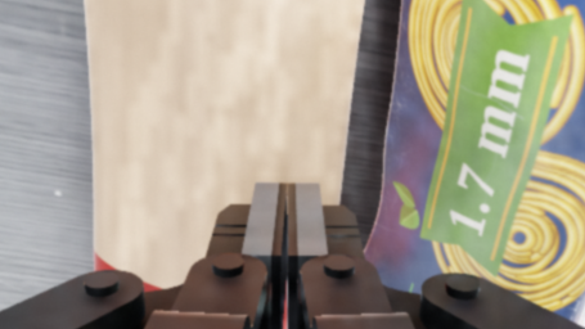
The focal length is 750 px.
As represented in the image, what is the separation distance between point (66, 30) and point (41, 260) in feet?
0.319

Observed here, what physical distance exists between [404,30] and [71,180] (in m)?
0.124

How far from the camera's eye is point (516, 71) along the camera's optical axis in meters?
0.158

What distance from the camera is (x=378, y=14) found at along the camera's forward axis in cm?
20.3

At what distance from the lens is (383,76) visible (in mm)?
216

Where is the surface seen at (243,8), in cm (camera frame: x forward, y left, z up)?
(15.4, 1.0, 3.2)

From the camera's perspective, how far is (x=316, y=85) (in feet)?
0.584

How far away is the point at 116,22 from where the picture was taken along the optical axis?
0.163 metres

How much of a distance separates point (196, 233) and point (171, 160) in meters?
0.027

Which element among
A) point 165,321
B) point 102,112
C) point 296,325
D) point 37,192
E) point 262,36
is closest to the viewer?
point 165,321

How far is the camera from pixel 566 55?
151 mm

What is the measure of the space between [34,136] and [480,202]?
136 millimetres

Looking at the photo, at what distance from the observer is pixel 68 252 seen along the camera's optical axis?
0.868 ft

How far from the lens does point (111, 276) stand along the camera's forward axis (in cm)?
11.1

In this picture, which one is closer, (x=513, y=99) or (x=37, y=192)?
(x=513, y=99)

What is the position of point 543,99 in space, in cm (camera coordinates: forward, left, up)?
(15.8, -5.4, 1.4)

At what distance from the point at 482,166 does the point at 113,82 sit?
9.0 centimetres

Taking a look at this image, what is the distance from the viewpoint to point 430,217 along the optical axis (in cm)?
19.8

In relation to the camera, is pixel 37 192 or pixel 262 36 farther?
pixel 37 192

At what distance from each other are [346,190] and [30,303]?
0.489ft

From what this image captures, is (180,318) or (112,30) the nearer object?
(180,318)

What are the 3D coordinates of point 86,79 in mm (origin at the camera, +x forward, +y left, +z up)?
(217, 60, 25)

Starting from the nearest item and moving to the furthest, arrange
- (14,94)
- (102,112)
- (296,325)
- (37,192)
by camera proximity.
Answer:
(296,325) < (102,112) < (14,94) < (37,192)
